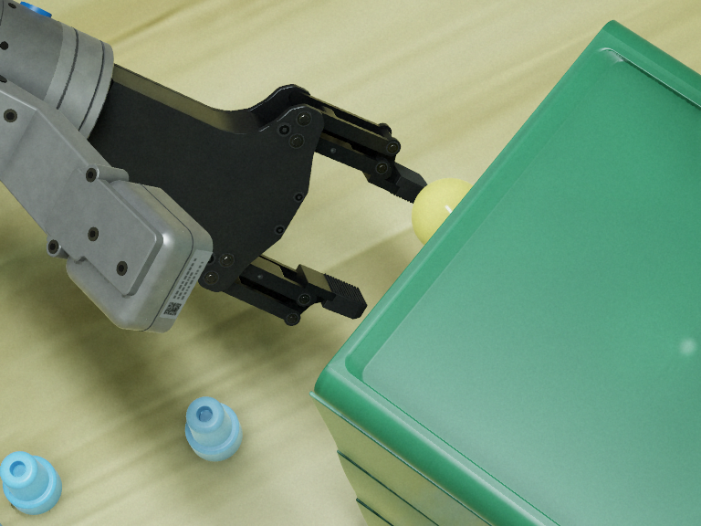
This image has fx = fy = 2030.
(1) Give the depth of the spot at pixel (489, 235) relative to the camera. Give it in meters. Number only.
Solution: 0.77
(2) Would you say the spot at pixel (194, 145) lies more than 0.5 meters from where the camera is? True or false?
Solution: true
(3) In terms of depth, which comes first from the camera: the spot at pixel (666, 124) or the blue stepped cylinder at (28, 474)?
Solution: spot at pixel (666, 124)
